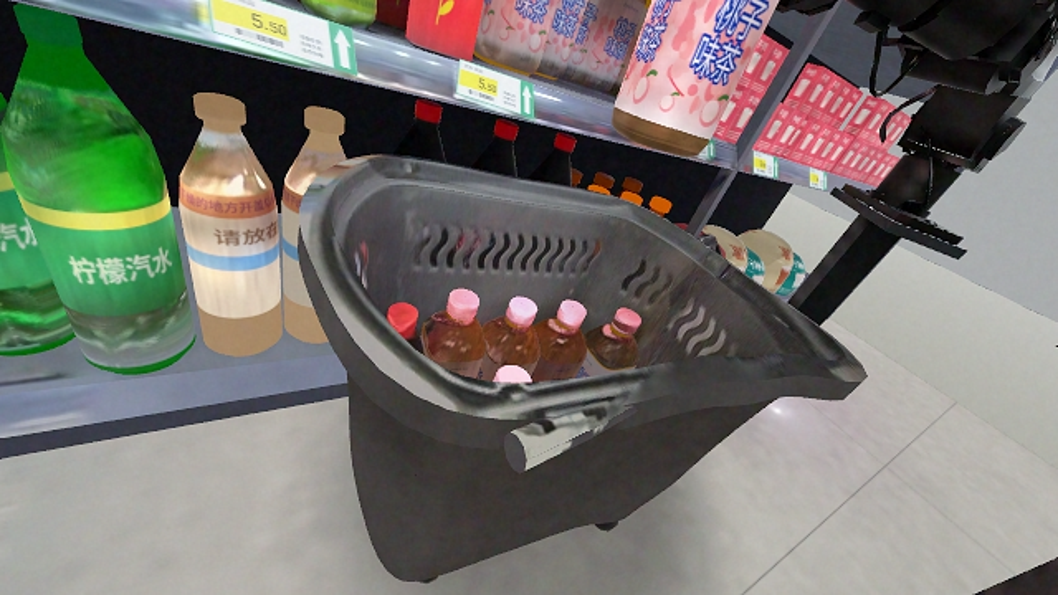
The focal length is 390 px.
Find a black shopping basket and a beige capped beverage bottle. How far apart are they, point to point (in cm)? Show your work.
Black shopping basket: pixel (420, 463), depth ≈ 27.0 cm
Beige capped beverage bottle: pixel (223, 167), depth ≈ 37.7 cm
Gap across the image ≈ 32.3 cm
Depth gap = 37.7 - 27.0 = 10.7 cm
Distance = sqrt(gap across the image^2 + depth gap^2) = sqrt(32.3^2 + 10.7^2) = 34.0 cm
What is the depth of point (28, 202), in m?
0.32
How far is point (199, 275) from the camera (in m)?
0.42
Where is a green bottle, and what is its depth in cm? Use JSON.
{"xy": [109, 207], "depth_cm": 33.6}
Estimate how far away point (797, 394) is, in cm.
32.8
